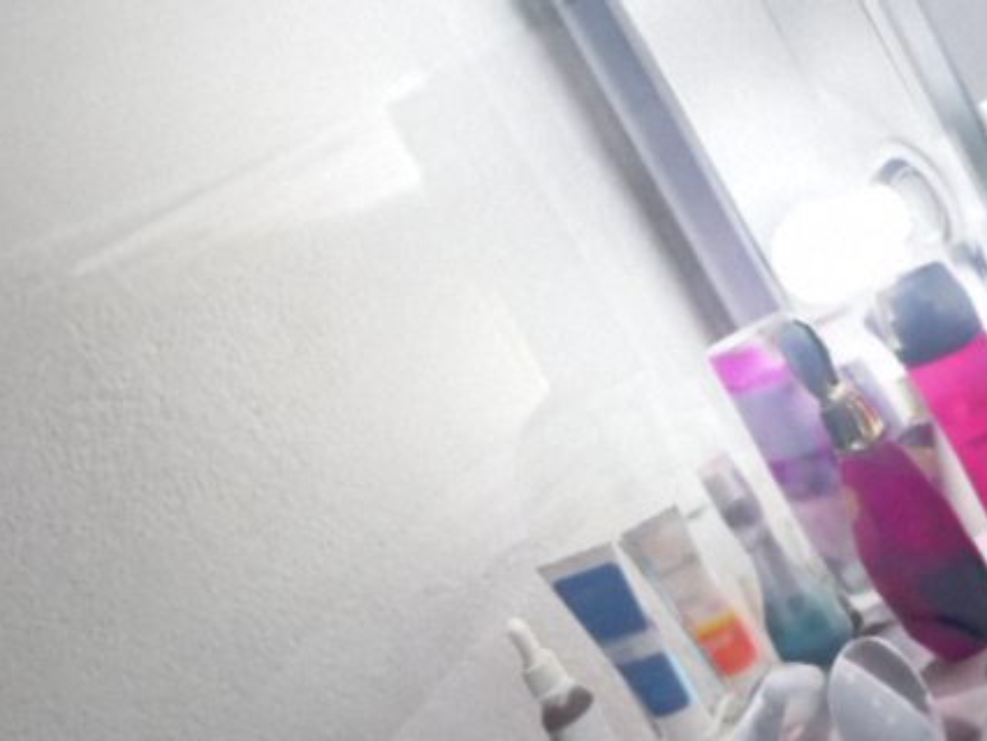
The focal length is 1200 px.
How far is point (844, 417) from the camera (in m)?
0.561
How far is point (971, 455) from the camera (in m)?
0.573
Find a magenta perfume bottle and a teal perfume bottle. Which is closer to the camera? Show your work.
Magenta perfume bottle: pixel (893, 540), depth ~ 55.8 cm
Teal perfume bottle: pixel (800, 637), depth ~ 64.4 cm
Comparison: 55.8 < 64.4
Answer: magenta perfume bottle
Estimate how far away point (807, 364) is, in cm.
55.9
